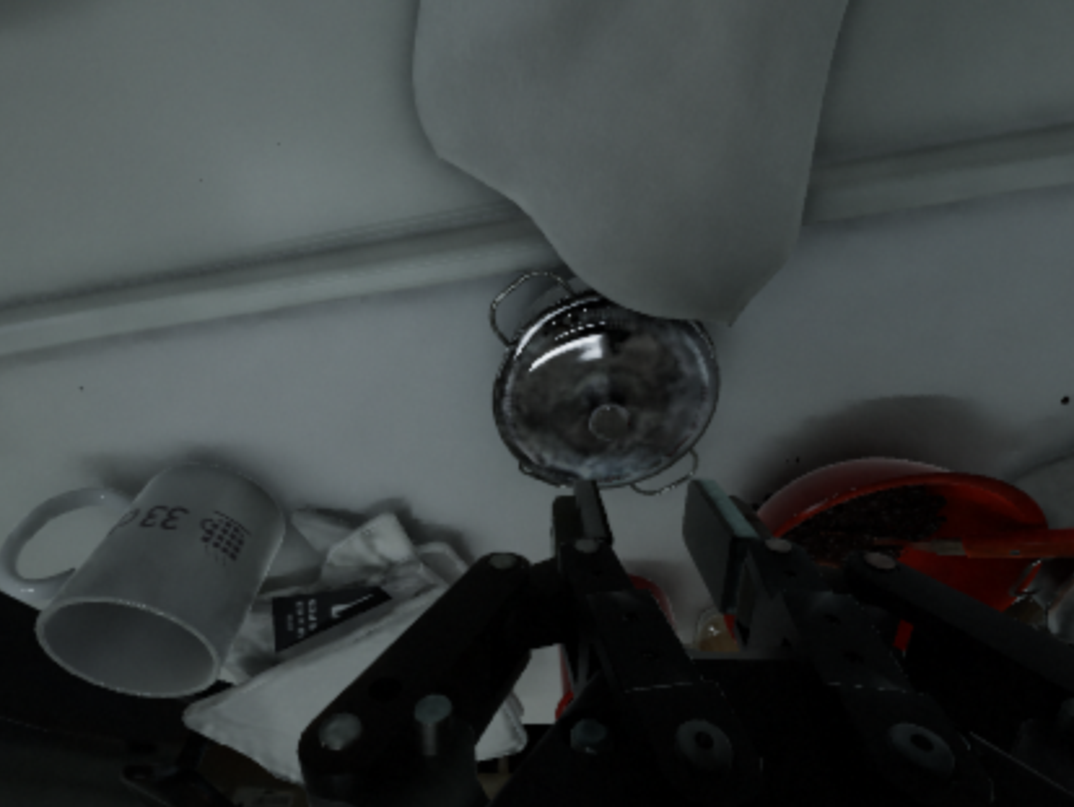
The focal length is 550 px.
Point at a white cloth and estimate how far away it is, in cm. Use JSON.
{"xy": [636, 53], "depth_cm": 16.4}
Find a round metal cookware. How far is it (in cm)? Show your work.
Location: (634, 416)
Opposite edges: (501, 366), (705, 423)
Span in pixels = √((705 - 501)² + (423 - 366)²) = 212 px
Actual span ≈ 9.5 cm
Distance = focal length · actual span / span in pixels = 550 · 9.5 / 212 = 24.6 cm
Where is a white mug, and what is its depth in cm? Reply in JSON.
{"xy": [169, 585], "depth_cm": 25.5}
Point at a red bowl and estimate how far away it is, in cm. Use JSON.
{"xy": [989, 509], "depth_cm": 29.3}
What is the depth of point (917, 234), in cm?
24.4
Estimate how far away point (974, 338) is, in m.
0.274
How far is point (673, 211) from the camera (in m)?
0.187
